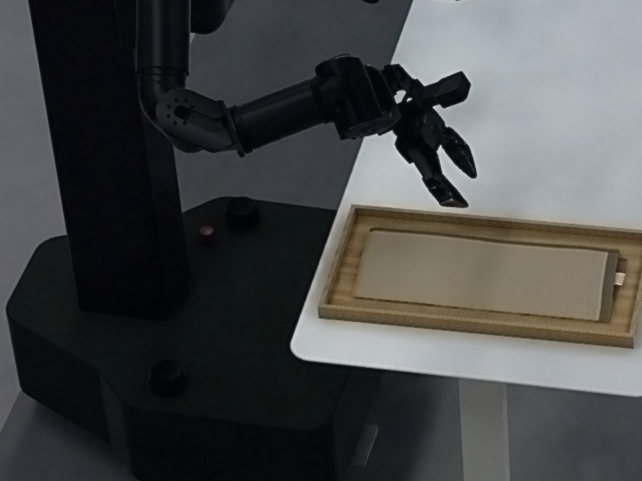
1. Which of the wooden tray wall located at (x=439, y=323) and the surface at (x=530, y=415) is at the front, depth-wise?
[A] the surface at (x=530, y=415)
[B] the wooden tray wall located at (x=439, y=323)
B
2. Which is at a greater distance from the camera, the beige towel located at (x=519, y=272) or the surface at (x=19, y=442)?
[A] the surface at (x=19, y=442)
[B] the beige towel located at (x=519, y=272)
A
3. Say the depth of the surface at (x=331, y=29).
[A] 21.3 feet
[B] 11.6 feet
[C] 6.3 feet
A
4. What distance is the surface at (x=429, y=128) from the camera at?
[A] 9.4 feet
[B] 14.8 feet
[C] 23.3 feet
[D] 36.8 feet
B
